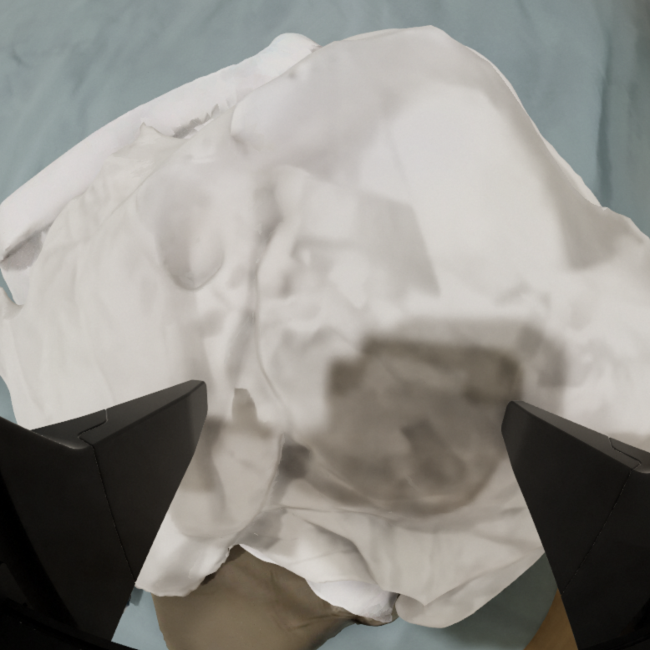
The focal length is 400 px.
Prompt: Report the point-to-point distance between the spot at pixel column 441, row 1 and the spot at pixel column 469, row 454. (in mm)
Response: 450

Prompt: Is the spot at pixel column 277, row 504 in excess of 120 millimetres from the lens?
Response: Yes

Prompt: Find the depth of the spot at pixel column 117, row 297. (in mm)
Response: 133

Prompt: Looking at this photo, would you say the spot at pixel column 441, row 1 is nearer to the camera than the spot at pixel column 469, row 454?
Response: No

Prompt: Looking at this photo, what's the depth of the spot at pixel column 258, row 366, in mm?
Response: 133

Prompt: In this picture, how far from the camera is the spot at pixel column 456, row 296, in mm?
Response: 109

